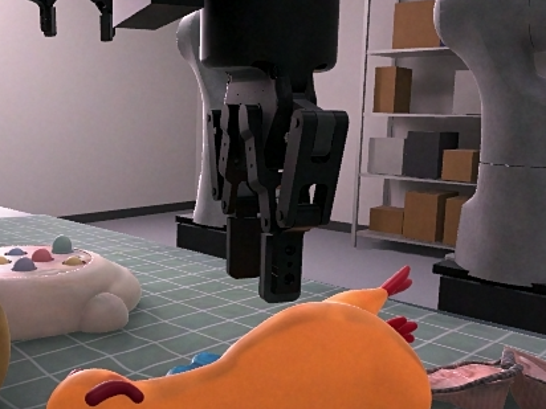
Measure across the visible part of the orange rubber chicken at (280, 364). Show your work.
True size ≈ 20.1 cm
Edge pixels: (47, 404), (407, 343)
Size in the image = √((407 - 47)² + (404 - 343)²) = 365 px
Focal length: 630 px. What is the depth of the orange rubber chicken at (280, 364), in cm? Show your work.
Distance = focal length × true size / size in the image = 630 × 20.1 / 365 = 34.7 cm
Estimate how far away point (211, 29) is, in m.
0.325
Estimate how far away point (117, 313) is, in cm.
56.7
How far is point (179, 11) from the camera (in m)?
0.298
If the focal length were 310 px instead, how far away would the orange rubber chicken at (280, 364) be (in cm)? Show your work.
Distance = focal length × true size / size in the image = 310 × 20.1 / 365 = 17.1 cm
